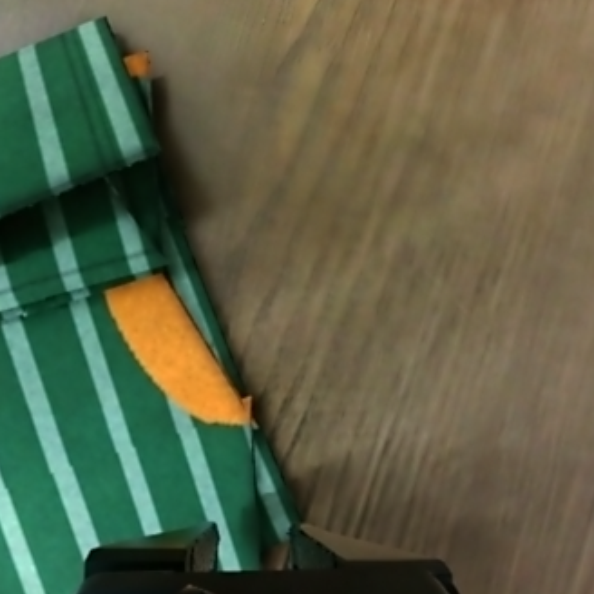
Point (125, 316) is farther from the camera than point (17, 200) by 3.8 centimetres.
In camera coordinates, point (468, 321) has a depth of 20.4 centimetres.
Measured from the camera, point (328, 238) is 19.1 centimetres away.
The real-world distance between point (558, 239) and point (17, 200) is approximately 22.4 centimetres.
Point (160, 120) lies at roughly 17.6 centimetres from the camera.
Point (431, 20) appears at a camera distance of 20.0 centimetres.
